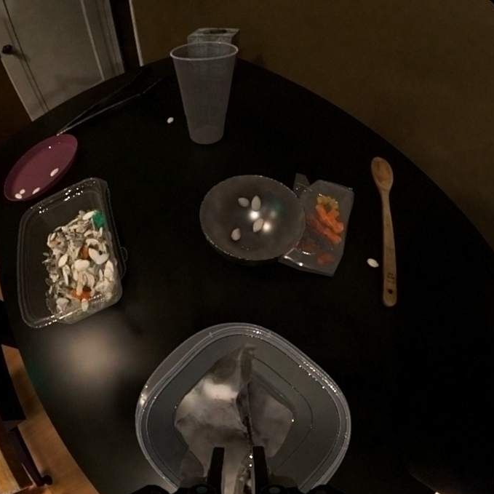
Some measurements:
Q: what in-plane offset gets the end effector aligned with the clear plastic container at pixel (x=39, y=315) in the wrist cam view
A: left: 232 millimetres and up: 71 millimetres
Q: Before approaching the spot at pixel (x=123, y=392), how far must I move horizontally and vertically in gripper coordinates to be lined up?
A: left: 134 millimetres and down: 16 millimetres
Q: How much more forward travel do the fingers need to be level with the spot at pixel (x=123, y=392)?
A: 135 millimetres
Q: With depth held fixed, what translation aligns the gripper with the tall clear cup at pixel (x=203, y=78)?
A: left: 50 millimetres and up: 391 millimetres
